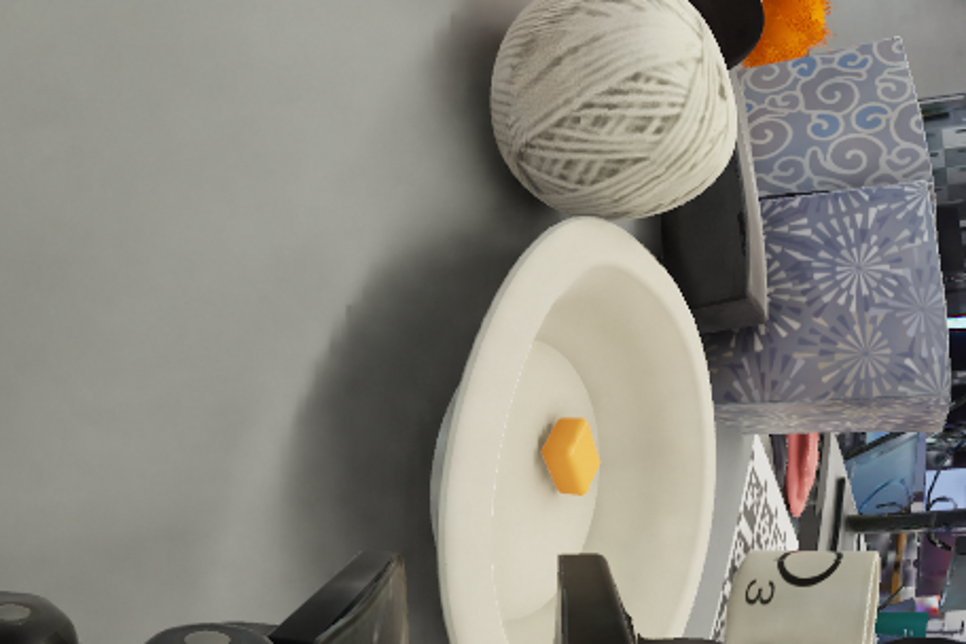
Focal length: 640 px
Relative to the jaws, the side-to-side position of the spot at pixel <803, 594> is 17cm to the right.
For the TCP to aim directly at the spot at pixel <691, 371>, the required in-plane correction is 6cm to the right and 4cm up.
For the fingertips to be even with the spot at pixel <691, 371>, the arm must advance 14cm.
Moving straight along its axis, the tool tip reaches the level of the spot at pixel <803, 594> after 28cm.
